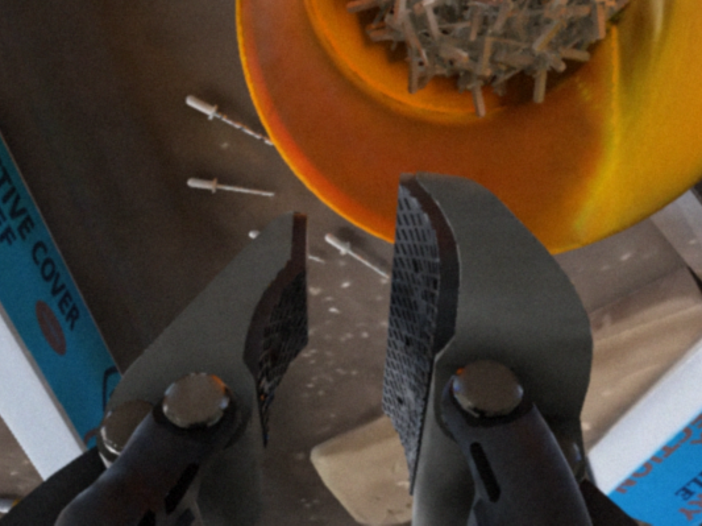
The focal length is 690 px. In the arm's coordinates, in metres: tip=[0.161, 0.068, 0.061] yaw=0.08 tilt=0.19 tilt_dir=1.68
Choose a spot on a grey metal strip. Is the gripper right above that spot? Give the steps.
Grey metal strip: at (696, 232)
Going straight down, the gripper lands at: (369, 29)
Offset right in the image ≈ 0.131 m
Offset up in the image ≈ -0.079 m
Image right, in the arm's axes = (cos(yaw), sin(yaw)) = (cos(0.08), sin(0.08)) = (0.997, 0.080)
Image up, in the arm's axes = (-sin(yaw), cos(yaw)) = (-0.080, 0.997)
Move = offset right × image right + offset up × image up = 0.131 × (0.997, 0.080) + (-0.079) × (-0.080, 0.997) = (0.137, -0.068) m
New position = tip + move = (0.161, 0.068) + (0.137, -0.068) = (0.298, 0.000) m
Length of the move = √(0.137² + (-0.068)²) = 0.153 m
Lined up (within 0.02 m)? 0.153 ≥ 0.02, so no
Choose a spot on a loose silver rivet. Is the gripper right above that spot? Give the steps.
Loose silver rivet: at (207, 185)
Going straight down, the gripper lands at: (369, 29)
Offset right in the image ≈ -0.062 m
Offset up in the image ≈ -0.063 m
Image right, in the arm's axes = (cos(yaw), sin(yaw)) = (cos(0.08), sin(0.08)) = (0.997, 0.080)
Image up, in the arm's axes = (-sin(yaw), cos(yaw)) = (-0.080, 0.997)
Move = offset right × image right + offset up × image up = -0.062 × (0.997, 0.080) + (-0.063) × (-0.080, 0.997) = (-0.057, -0.068) m
New position = tip + move = (0.161, 0.068) + (-0.057, -0.068) = (0.104, 0.000) m
Length of the move = √((-0.057)² + (-0.068)²) = 0.089 m
Lined up (within 0.02 m)? 0.089 ≥ 0.02, so no
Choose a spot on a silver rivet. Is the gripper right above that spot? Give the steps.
Silver rivet: at (198, 102)
Going straight down, the gripper lands at: (369, 29)
Offset right in the image ≈ -0.061 m
Offset up in the image ≈ -0.028 m
Image right, in the arm's axes = (cos(yaw), sin(yaw)) = (cos(0.08), sin(0.08)) = (0.997, 0.080)
Image up, in the arm's axes = (-sin(yaw), cos(yaw)) = (-0.080, 0.997)
Move = offset right × image right + offset up × image up = -0.061 × (0.997, 0.080) + (-0.028) × (-0.080, 0.997) = (-0.059, -0.033) m
New position = tip + move = (0.161, 0.068) + (-0.059, -0.033) = (0.102, 0.035) m
Length of the move = √((-0.059)² + (-0.033)²) = 0.068 m
Lined up (within 0.02 m)? 0.068 ≥ 0.02, so no
